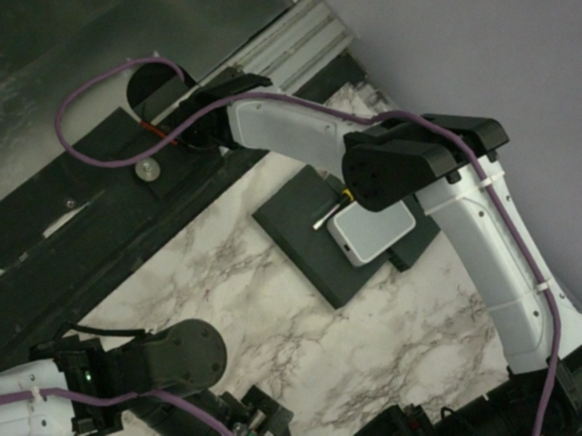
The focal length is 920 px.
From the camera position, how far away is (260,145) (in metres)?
0.983

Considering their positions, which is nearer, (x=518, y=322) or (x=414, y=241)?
(x=518, y=322)

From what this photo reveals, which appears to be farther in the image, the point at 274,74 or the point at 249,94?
the point at 274,74

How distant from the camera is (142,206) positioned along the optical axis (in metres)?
1.082

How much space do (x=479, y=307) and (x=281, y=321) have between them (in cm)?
29.3

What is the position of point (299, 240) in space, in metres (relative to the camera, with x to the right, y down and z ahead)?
(0.011, 0.027, 1.125)

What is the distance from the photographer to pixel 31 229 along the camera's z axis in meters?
1.020

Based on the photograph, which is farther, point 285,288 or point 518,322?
point 285,288

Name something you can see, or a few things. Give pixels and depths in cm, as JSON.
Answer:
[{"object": "dark network switch", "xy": [334, 267], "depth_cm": 113.3}, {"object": "small white network switch", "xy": [355, 232], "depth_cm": 113.5}]

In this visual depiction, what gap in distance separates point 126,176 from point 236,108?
0.185m

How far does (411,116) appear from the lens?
0.799 m

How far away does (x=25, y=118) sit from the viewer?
3.465ft

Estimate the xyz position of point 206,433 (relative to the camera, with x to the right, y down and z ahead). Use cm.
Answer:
(-7.2, 18.5, 78.9)

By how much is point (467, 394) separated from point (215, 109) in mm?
500

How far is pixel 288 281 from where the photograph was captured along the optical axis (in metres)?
1.133

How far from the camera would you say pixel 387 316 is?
3.857 feet

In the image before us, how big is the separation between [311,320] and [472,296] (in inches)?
9.65

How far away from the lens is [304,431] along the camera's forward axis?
108.2 cm
